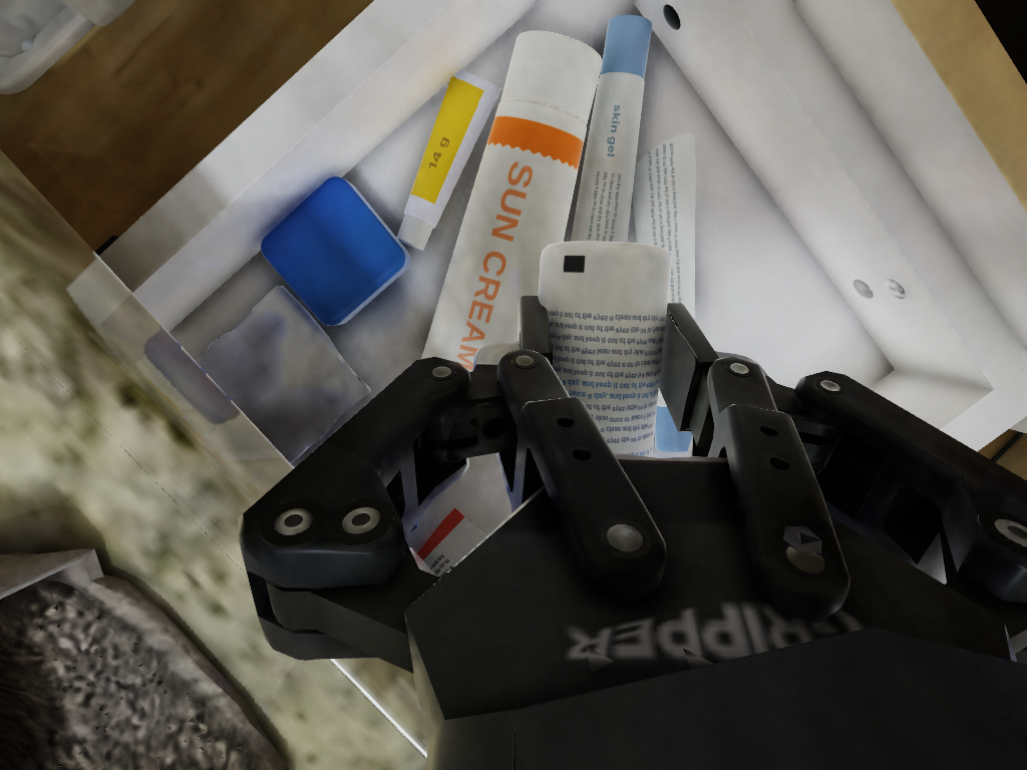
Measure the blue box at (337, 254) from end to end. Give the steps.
Actual span ≈ 4.5 cm
Endpoints: (295, 206), (375, 296)
Span in the image = √((375 − 295)² + (296 − 206)²) = 120 px
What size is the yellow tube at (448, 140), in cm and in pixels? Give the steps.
Actual span ≈ 6.2 cm
Endpoints: (412, 216), (479, 77)
Span in the image = √((479 − 412)² + (216 − 77)²) = 154 px
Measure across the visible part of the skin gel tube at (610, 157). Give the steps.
Actual span ≈ 2.0 cm
Endpoints: (584, 155), (635, 160)
Span in the image = √((635 − 584)² + (160 − 155)²) = 51 px
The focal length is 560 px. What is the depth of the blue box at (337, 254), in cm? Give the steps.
Distance = focal length × actual span / span in the image = 560 × 4.5 / 120 = 21.0 cm
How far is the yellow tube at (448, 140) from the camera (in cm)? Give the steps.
Distance = focal length × actual span / span in the image = 560 × 6.2 / 154 = 22.5 cm
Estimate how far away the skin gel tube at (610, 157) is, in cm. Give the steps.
Distance = focal length × actual span / span in the image = 560 × 2.0 / 51 = 22.0 cm
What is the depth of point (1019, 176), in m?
0.154
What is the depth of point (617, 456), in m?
0.104
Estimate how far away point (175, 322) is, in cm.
23.5
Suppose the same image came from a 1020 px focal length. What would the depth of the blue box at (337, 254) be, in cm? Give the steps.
Distance = focal length × actual span / span in the image = 1020 × 4.5 / 120 = 38.2 cm
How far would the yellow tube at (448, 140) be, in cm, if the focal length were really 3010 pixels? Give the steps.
Distance = focal length × actual span / span in the image = 3010 × 6.2 / 154 = 121.2 cm
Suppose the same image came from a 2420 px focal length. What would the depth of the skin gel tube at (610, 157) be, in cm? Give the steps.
Distance = focal length × actual span / span in the image = 2420 × 2.0 / 51 = 94.9 cm
